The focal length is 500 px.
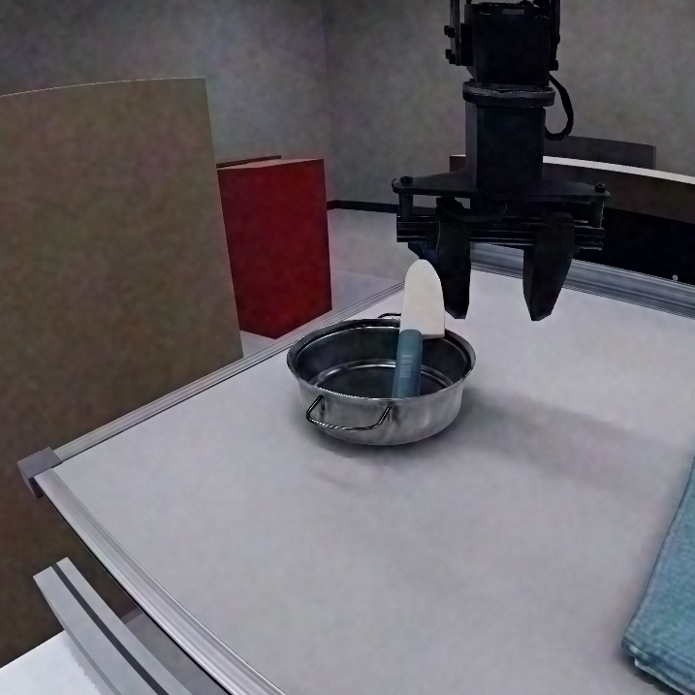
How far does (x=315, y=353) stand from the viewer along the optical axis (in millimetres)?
286

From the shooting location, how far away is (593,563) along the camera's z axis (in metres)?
0.160

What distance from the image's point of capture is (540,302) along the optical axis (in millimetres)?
228

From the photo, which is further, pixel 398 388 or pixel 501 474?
pixel 398 388

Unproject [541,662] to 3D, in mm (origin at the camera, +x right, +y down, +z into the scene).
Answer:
(63, 95, 126)

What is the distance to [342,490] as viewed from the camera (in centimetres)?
20.6

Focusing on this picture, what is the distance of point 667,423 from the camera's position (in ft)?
0.785

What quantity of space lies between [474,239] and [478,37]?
0.297ft

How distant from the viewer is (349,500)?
0.201m

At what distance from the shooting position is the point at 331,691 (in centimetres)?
12.1

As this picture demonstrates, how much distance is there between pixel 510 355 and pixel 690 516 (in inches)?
6.83

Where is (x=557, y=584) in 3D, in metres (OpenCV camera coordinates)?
(0.076, 0.082, 0.153)

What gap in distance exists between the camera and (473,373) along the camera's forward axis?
30.0cm

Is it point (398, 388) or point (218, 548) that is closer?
point (218, 548)

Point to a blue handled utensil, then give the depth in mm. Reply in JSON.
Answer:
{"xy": [419, 296], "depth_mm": 308}

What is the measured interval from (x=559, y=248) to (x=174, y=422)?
0.212 metres

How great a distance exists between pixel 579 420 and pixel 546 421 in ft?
0.064

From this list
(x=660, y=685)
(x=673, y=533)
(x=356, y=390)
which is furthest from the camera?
(x=356, y=390)
